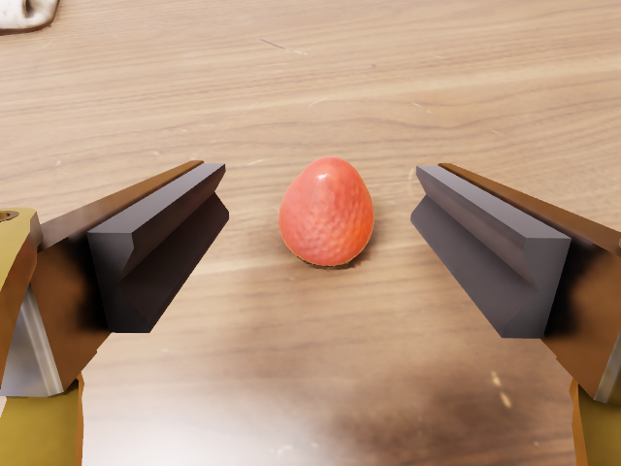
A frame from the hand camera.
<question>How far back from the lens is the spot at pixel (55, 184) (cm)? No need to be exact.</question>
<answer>The camera is 19 centimeters from the spot at pixel (55, 184).</answer>
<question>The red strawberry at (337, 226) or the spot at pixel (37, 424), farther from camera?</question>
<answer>That would be the red strawberry at (337, 226).</answer>
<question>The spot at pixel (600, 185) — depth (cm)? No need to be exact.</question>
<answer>Roughly 18 centimeters from the viewpoint.</answer>
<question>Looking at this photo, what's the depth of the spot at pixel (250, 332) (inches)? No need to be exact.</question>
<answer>Depth: 6 inches.</answer>
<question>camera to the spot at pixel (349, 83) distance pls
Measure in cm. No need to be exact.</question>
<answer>I'd estimate 23 centimeters.</answer>
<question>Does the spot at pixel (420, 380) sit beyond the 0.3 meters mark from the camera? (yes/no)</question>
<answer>no</answer>
